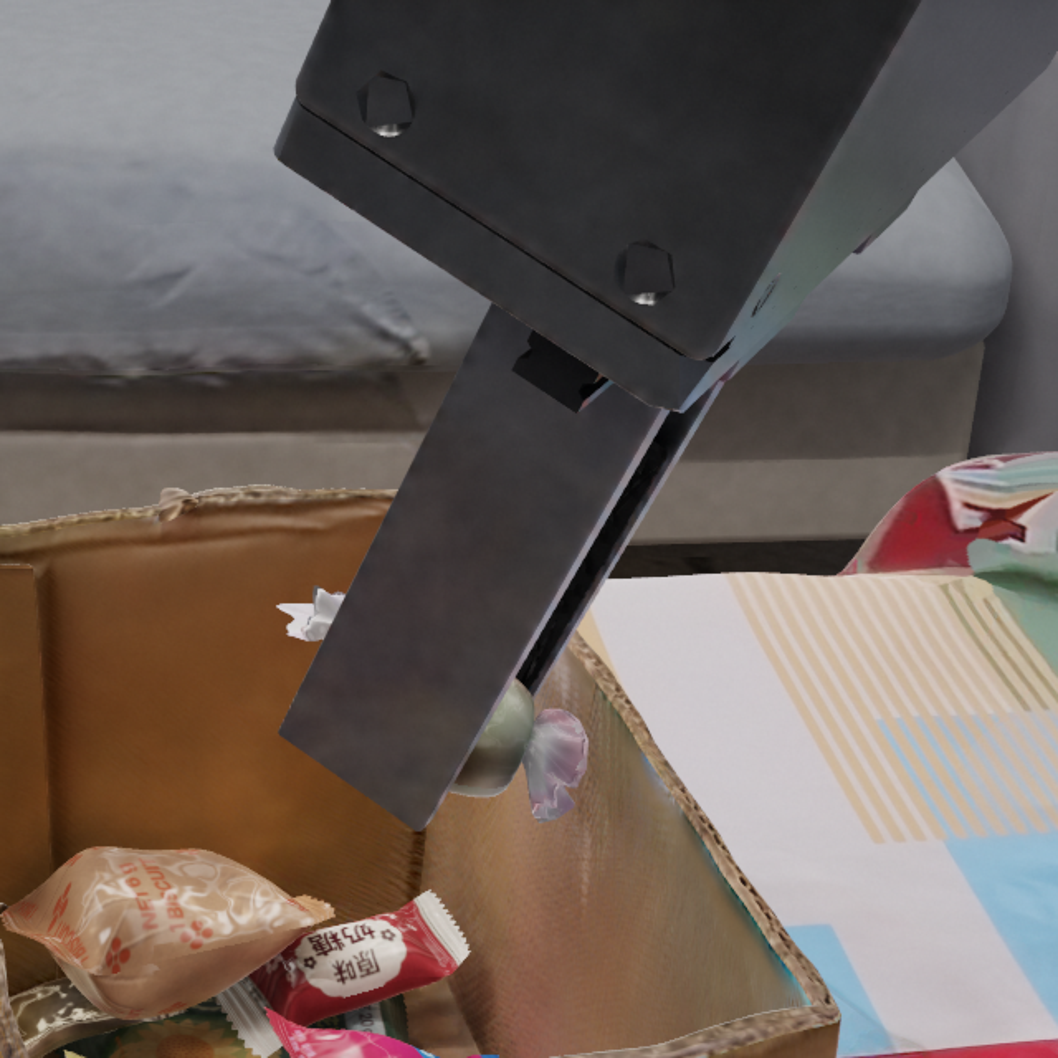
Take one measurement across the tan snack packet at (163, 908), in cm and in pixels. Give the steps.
Actual size ~ 4.5 cm
Edge pixels: (122, 848), (219, 992)
Size in pixels = sqrt((219 - 122)**2 + (992 - 848)**2) = 174 px
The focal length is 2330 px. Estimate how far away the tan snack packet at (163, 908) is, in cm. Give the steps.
Distance from the camera = focal length * actual size / size in pixels = 2330 * 4.5 / 174 = 60.3 cm
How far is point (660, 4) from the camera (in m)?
0.19
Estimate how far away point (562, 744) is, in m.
0.32
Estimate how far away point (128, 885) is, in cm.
58.4
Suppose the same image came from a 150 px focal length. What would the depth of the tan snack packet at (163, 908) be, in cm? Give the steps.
Distance from the camera = focal length * actual size / size in pixels = 150 * 4.5 / 174 = 3.9 cm
